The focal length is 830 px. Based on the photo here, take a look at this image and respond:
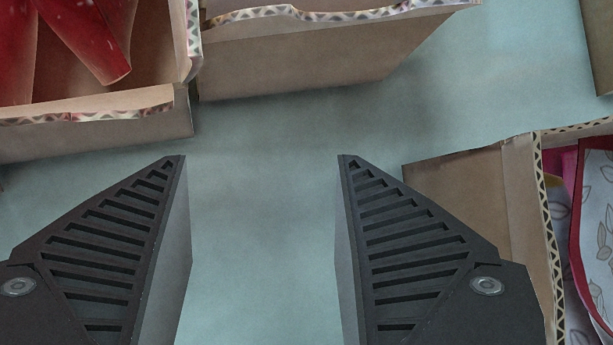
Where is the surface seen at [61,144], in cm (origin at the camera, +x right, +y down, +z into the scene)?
(-12.3, -1.4, 41.5)

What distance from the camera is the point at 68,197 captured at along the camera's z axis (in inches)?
17.91

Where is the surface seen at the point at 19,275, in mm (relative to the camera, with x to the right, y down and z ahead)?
(-48, 17, 137)

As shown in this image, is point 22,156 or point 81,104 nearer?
point 81,104

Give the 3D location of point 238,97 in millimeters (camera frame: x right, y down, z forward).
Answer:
(-38, -42, 469)

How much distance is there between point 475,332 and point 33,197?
37.2 centimetres

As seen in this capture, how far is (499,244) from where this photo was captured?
356 millimetres

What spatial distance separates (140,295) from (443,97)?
37.8 cm

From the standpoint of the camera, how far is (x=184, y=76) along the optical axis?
1.047ft

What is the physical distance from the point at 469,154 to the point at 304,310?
0.146m

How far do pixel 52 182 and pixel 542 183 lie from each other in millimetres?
276

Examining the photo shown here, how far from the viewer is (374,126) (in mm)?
482

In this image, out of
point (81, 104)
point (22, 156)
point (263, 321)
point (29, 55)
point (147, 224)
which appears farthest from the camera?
point (263, 321)

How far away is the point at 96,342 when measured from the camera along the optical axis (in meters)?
0.123

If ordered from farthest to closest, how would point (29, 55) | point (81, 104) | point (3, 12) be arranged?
1. point (29, 55)
2. point (3, 12)
3. point (81, 104)

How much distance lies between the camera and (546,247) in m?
0.290

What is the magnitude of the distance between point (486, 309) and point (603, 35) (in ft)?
1.288

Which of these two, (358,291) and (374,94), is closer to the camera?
(358,291)

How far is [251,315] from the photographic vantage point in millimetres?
467

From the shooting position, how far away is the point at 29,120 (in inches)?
11.29

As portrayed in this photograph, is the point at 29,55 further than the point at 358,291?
Yes

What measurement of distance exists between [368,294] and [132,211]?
5.1 centimetres

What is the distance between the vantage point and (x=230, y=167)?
46.9cm
